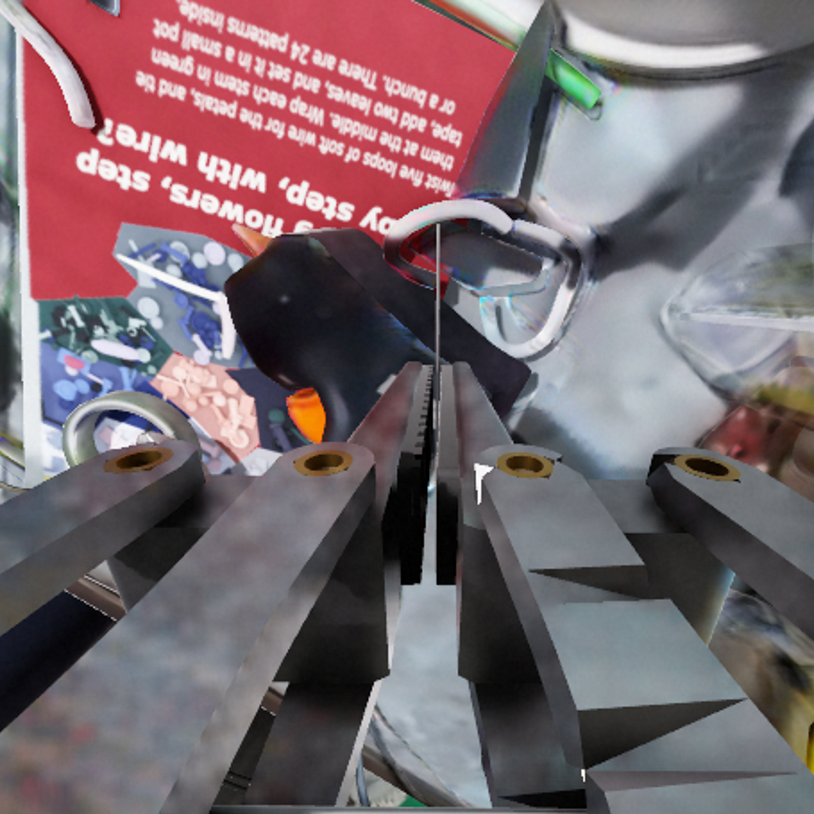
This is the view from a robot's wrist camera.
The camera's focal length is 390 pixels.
Using the gripper's own axes, the move from the fingertips to the green pipe cleaner seen at (501, 25) is 2.1cm right, 11.1cm up and 6.6cm forward.
Ignoring sideways offset, the whitish curved rod seen at (8, 6) is ahead of the fingertips along the gripper's axis by 5.5cm.
To center the whitish curved rod seen at (8, 6) on the tool axis, the gripper moves 13.3cm left and 11.1cm up.
